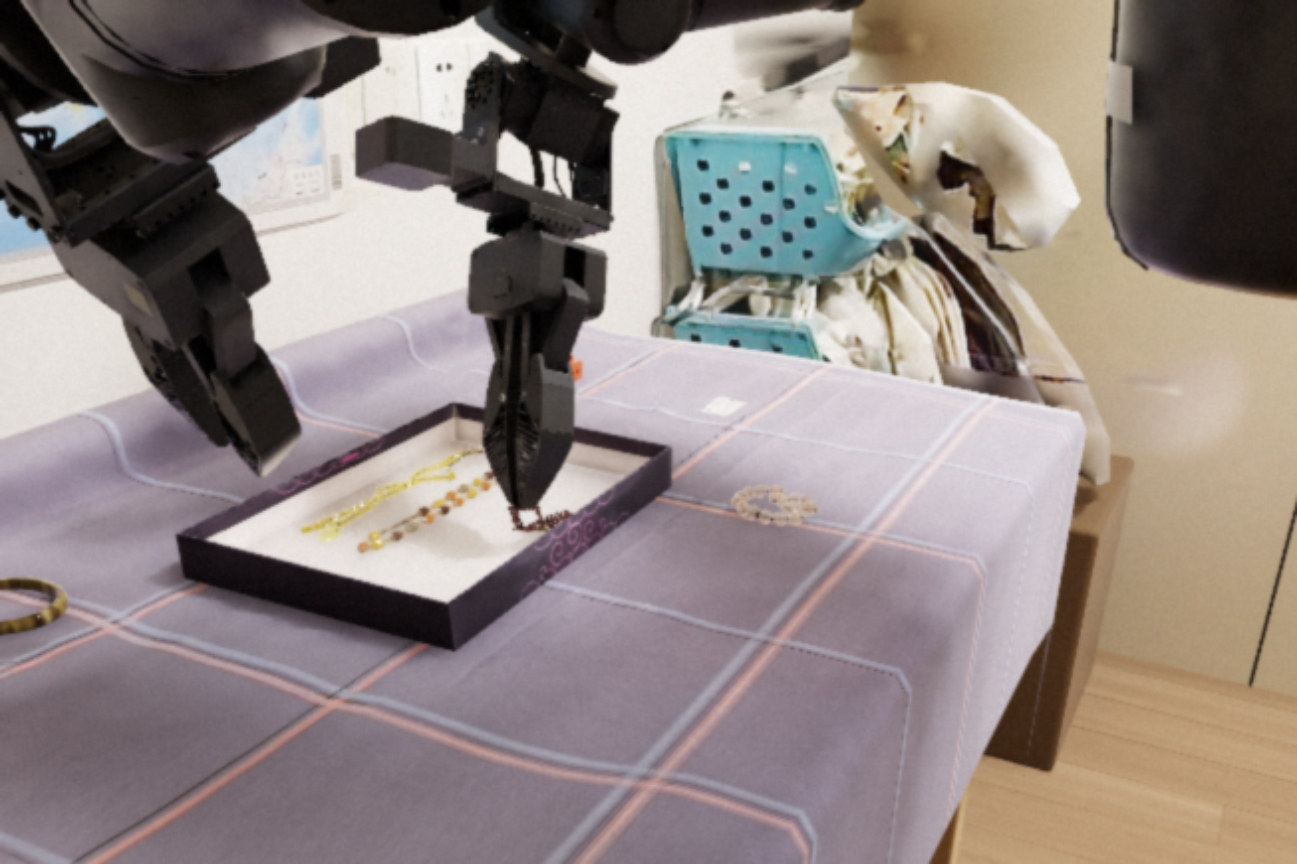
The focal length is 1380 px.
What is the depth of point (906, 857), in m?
0.916
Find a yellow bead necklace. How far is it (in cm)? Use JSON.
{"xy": [326, 527], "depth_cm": 90.4}
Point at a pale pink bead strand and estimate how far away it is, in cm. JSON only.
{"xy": [805, 507], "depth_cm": 101.0}
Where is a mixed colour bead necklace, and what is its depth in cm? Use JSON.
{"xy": [465, 489], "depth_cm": 99.0}
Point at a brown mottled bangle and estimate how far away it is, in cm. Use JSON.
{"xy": [22, 582], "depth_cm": 80.3}
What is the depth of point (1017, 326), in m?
1.926
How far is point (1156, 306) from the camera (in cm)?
229.9
